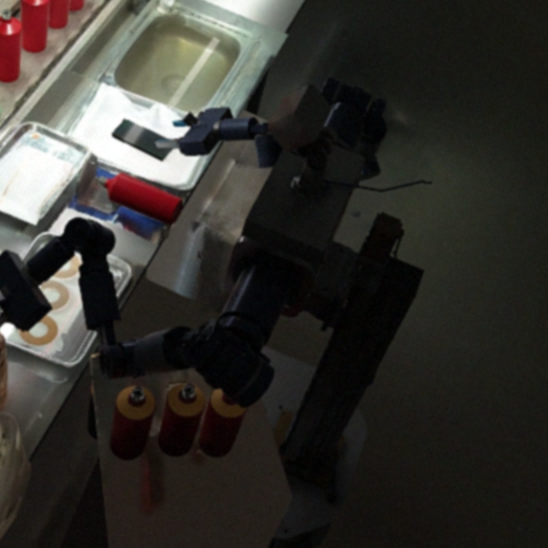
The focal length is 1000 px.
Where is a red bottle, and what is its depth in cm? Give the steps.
Pixel: (126, 191)
Edges: (98, 179), (179, 214)
Size in the image = sqrt((179 - 98)**2 + (214 - 179)**2) = 88 px
Physical size ~ 22.0 cm
Depth = focal length * physical size / size in the image = 1000 * 22.0 / 88 = 250.0 cm
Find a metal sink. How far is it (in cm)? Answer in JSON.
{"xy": [184, 22], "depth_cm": 311.0}
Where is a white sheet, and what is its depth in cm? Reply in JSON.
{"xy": [15, 195], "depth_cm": 244.1}
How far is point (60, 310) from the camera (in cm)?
230.5
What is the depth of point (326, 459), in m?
2.605
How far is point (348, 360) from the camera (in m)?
2.283
